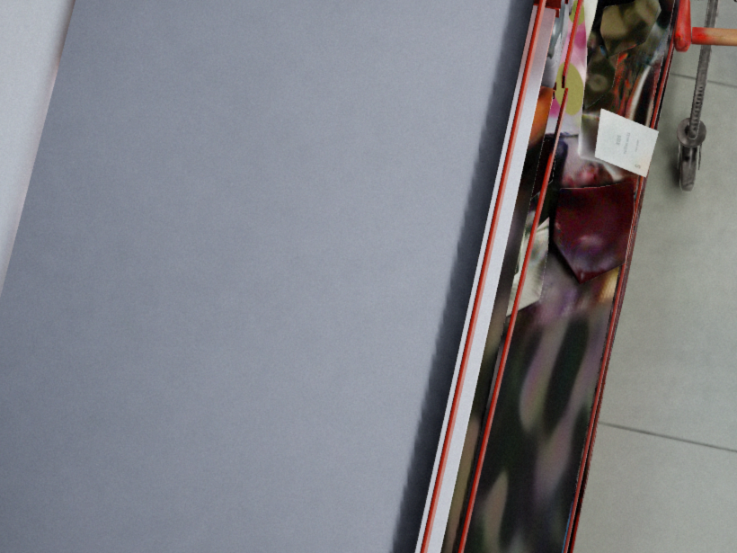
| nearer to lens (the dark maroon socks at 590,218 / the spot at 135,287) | spot at 135,287 |
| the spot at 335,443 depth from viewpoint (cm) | 341 |
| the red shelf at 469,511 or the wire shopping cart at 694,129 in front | red shelf |
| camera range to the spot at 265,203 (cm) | 348 |
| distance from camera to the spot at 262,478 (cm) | 340 |
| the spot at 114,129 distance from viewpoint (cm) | 350 |
